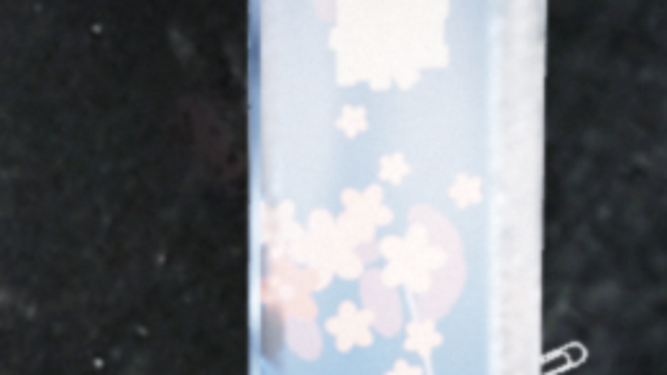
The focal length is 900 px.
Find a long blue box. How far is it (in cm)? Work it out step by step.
Pixel: (359, 1)
Edges: (248, 211), (541, 211)
Size in the image = 541 - 248 = 293 px
Physical size ≈ 4.9 cm
Distance from the camera = focal length · physical size / size in the image = 900 · 4.9 / 293 = 15.1 cm
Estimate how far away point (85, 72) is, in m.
0.290
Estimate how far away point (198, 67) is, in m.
0.290
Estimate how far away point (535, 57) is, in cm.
14.6
